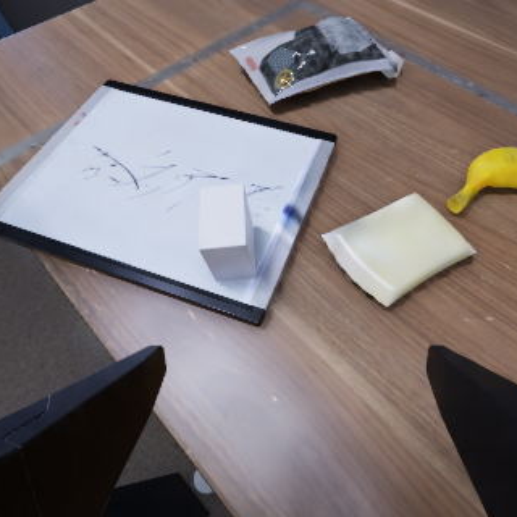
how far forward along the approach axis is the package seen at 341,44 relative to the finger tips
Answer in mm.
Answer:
322 mm from the fingertips.
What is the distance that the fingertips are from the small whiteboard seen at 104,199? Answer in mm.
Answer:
It's 283 mm.
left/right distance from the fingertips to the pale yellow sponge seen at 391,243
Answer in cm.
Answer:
Probably 7.6 cm right.
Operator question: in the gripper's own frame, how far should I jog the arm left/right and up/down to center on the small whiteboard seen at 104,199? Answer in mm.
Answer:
It's 180 mm left and 25 mm up in the gripper's frame.
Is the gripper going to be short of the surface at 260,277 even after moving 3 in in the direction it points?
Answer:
yes
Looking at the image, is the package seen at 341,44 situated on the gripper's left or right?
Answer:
Right!
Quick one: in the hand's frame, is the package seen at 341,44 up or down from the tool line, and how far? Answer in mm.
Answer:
In the gripper's own frame, the vertical correction needed to align with the package seen at 341,44 is 178 mm up.
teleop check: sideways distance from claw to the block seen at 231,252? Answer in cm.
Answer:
For the block seen at 231,252: 4.6 cm left.
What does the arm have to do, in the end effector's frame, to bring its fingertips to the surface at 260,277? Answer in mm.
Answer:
The hand-frame displacement from the fingertips to the surface at 260,277 is 31 mm left, 30 mm down and 161 mm forward.
